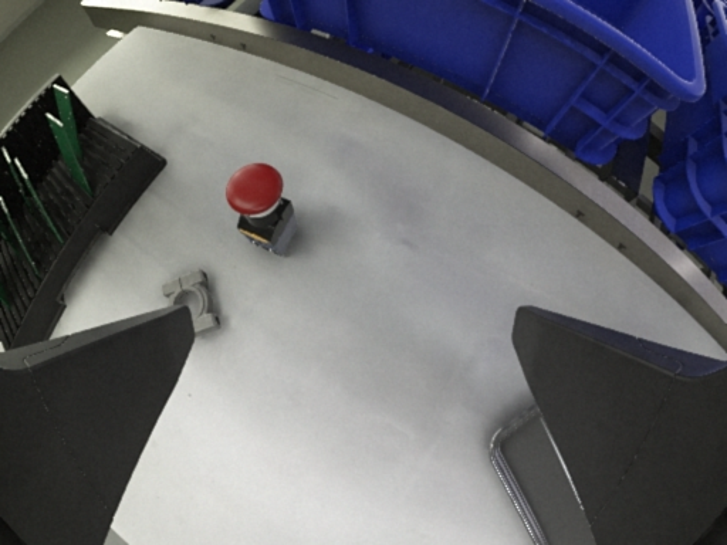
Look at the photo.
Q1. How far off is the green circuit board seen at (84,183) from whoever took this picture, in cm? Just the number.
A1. 23.7

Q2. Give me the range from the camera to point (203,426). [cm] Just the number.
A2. 22.6

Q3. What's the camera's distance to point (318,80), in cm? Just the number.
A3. 32.7

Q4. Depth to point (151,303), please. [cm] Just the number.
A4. 25.2

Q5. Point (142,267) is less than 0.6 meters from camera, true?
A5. yes

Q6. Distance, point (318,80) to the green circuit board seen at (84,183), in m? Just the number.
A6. 0.256

